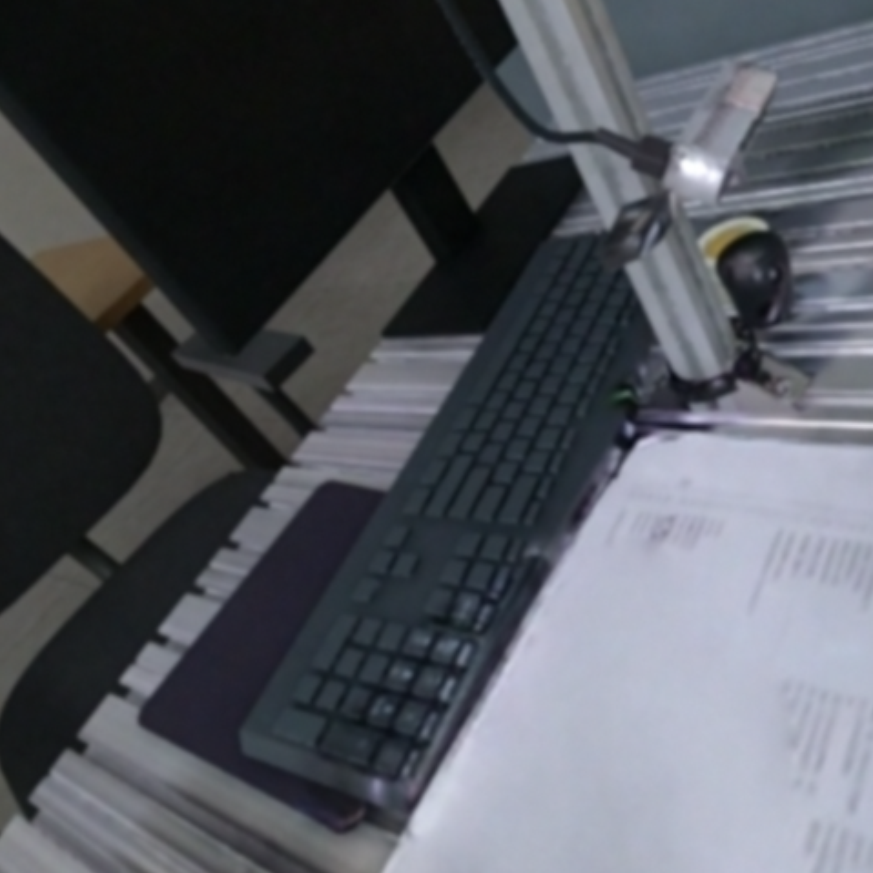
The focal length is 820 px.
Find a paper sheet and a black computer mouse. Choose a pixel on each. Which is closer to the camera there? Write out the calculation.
Paper sheet: pixel (713, 675), depth ≈ 36.3 cm
Black computer mouse: pixel (764, 263), depth ≈ 48.7 cm
Comparison: 36.3 < 48.7
Answer: paper sheet
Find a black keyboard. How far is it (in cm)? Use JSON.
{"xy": [349, 733], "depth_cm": 40.9}
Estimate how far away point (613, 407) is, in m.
0.51
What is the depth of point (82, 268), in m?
1.54
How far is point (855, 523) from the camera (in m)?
0.39
